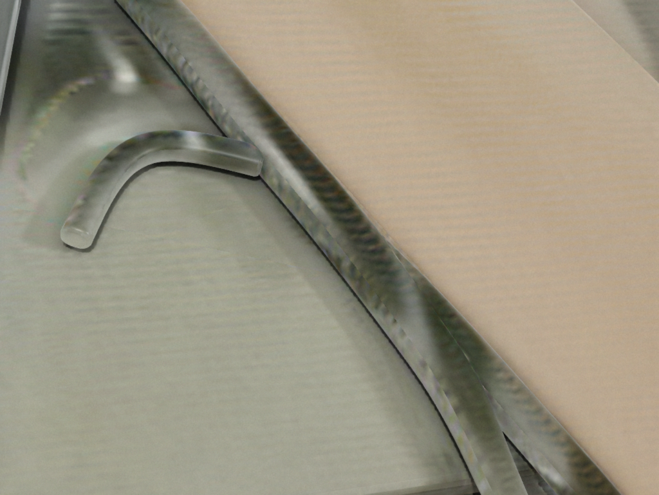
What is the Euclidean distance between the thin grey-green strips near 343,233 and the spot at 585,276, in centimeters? Approx. 8.1 cm
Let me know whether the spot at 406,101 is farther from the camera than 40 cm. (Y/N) Y
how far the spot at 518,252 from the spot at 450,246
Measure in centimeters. Approx. 2.2 cm
